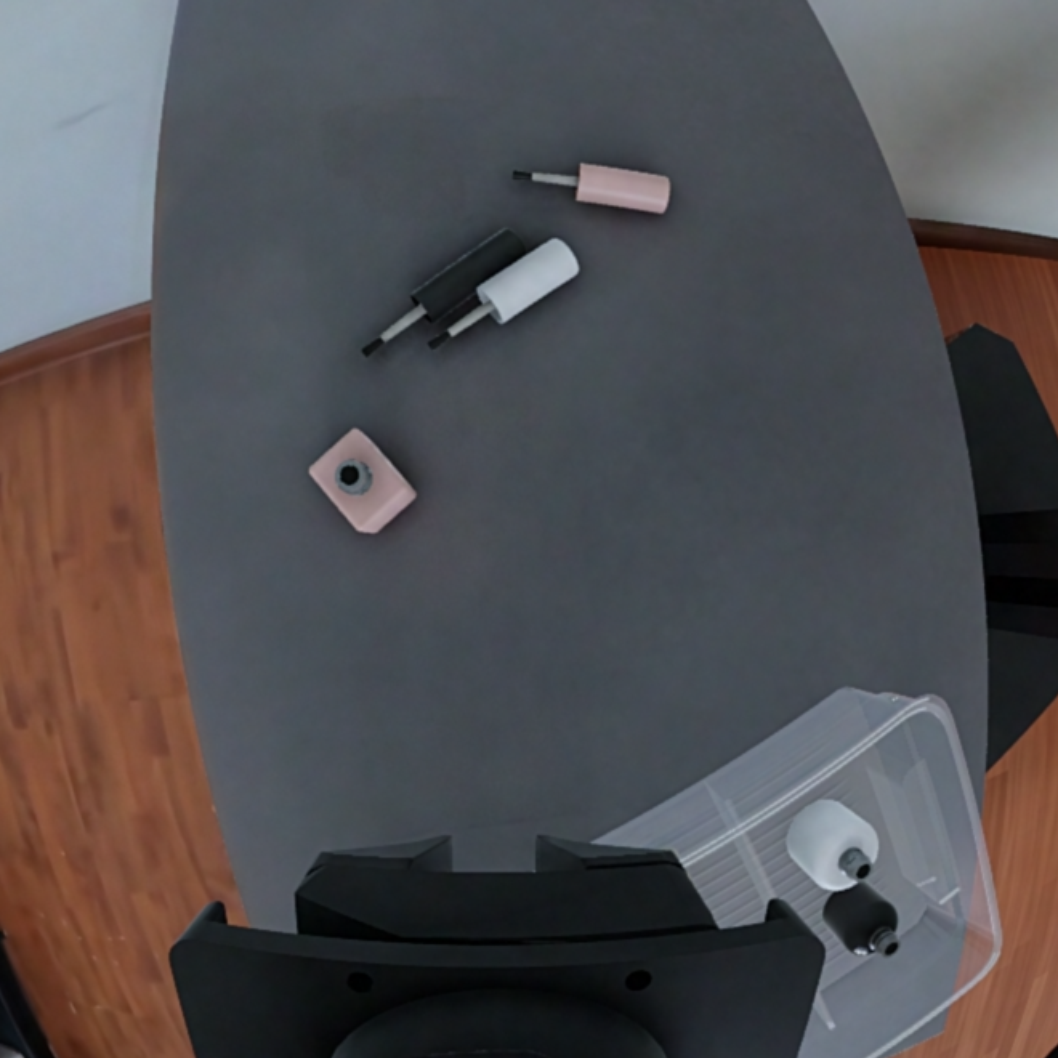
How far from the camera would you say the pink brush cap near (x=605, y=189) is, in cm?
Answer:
25.3 centimetres.
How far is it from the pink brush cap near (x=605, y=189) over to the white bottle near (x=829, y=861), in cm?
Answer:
31.2 centimetres.
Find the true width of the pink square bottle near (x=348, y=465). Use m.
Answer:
0.025 metres.
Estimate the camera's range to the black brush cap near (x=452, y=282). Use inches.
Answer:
9.9 inches.
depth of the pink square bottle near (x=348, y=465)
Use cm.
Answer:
22.4 centimetres.
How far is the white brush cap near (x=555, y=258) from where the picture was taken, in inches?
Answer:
9.8 inches.
